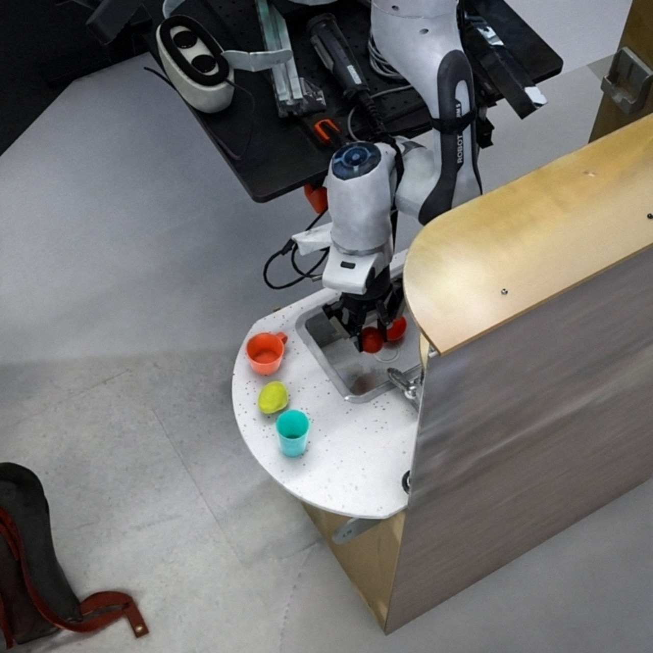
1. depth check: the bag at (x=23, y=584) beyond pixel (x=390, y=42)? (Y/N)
Y
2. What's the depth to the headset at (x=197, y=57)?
about 188 cm
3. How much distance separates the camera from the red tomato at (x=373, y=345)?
about 180 cm
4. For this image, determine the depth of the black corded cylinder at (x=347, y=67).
about 189 cm
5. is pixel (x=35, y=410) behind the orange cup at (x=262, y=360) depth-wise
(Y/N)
Y
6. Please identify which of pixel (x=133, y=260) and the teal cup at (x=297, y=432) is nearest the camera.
the teal cup at (x=297, y=432)
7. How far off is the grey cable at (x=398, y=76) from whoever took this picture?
about 192 cm
